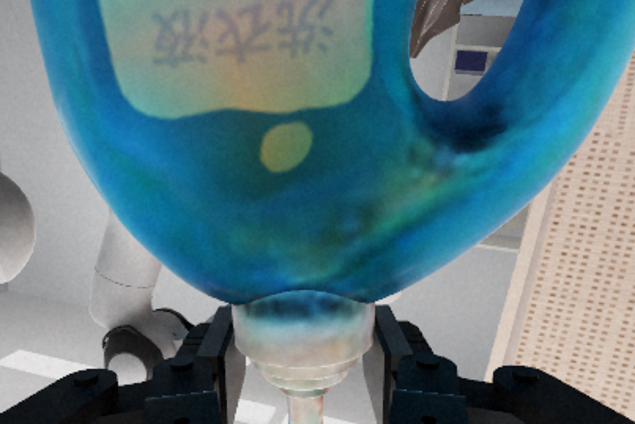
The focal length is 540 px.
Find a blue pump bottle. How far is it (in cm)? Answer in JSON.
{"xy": [188, 26], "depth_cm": 9.8}
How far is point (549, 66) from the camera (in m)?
0.109
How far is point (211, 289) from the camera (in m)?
0.125
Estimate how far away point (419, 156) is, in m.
0.109
